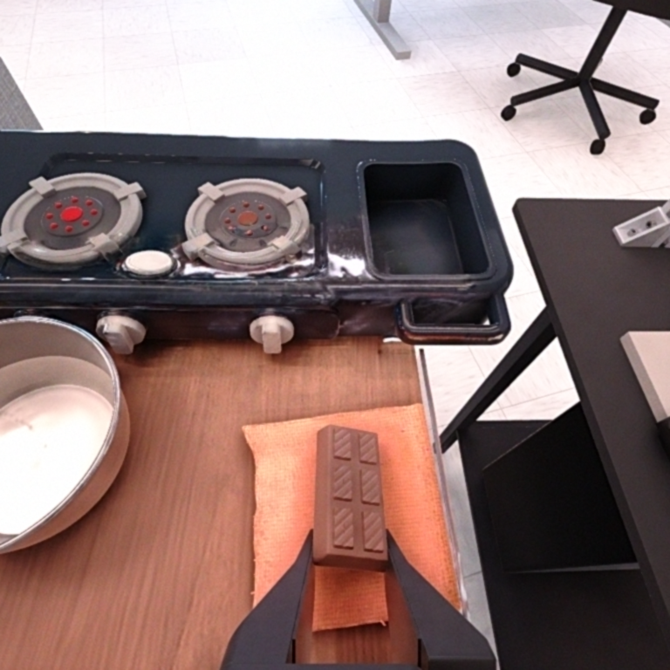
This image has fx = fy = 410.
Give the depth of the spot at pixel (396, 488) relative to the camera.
22.2 centimeters

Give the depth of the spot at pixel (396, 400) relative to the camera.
26.0 centimeters

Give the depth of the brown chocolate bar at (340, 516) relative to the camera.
18.2 centimeters

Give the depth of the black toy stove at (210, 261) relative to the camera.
25.3 centimeters

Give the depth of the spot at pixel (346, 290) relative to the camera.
24.6 centimeters

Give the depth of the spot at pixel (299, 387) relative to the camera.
26.1 centimeters

